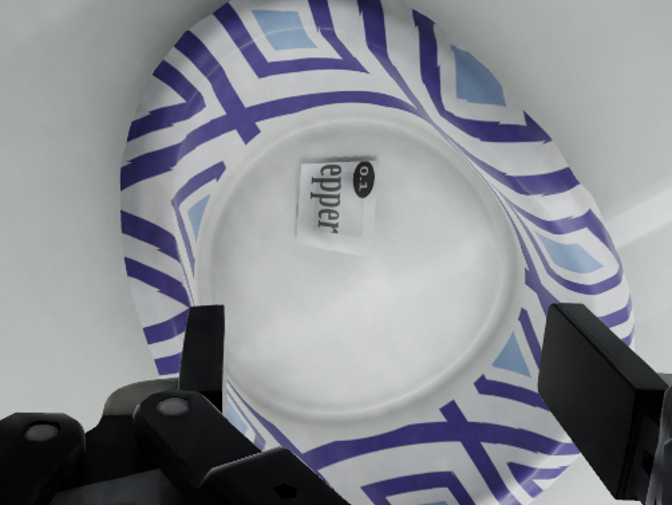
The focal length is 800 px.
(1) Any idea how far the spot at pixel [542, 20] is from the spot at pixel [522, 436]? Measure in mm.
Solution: Approximately 122 mm.
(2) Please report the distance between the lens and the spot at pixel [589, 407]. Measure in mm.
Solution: Approximately 151 mm.
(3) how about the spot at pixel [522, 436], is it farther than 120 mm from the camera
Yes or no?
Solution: Yes.
